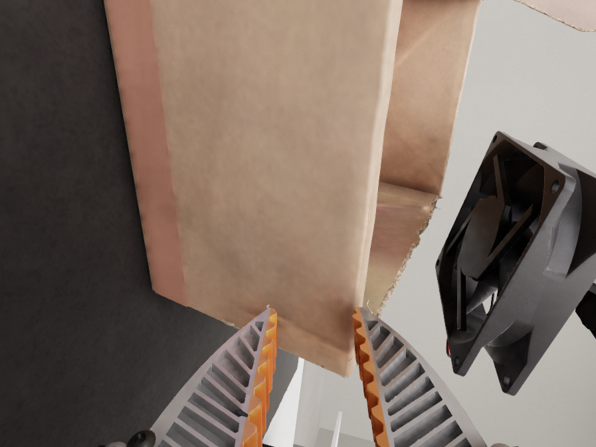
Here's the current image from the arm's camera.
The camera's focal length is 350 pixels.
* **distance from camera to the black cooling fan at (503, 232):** 0.147 m.
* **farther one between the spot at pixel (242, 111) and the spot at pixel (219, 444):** The spot at pixel (242, 111).
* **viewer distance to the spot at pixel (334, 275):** 0.096 m.
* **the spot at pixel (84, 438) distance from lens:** 0.127 m.
